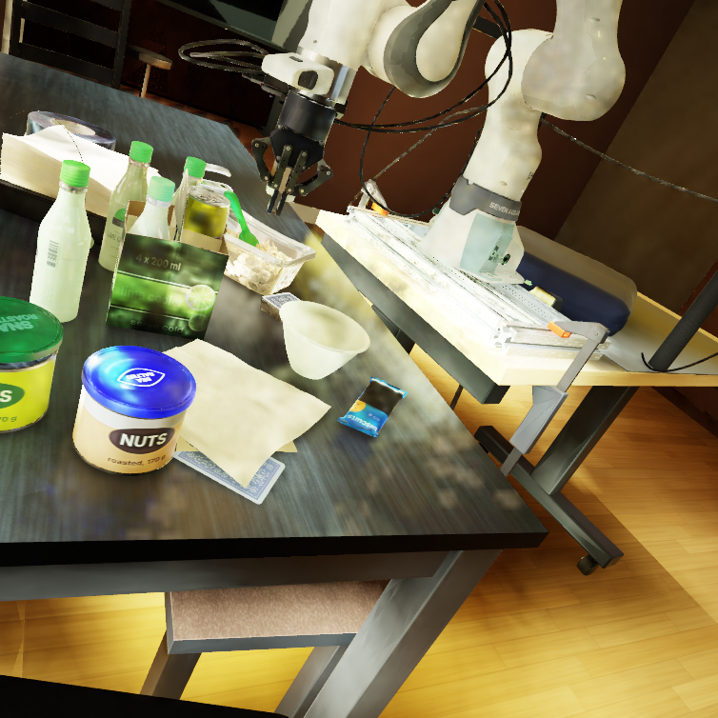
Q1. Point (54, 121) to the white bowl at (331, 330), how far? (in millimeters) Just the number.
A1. 743

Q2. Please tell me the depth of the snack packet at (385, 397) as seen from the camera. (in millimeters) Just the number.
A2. 703

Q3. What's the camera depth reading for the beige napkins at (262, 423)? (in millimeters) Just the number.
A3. 563

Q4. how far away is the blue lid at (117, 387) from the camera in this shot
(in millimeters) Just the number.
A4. 427

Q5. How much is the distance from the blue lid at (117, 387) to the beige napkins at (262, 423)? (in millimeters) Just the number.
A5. 168

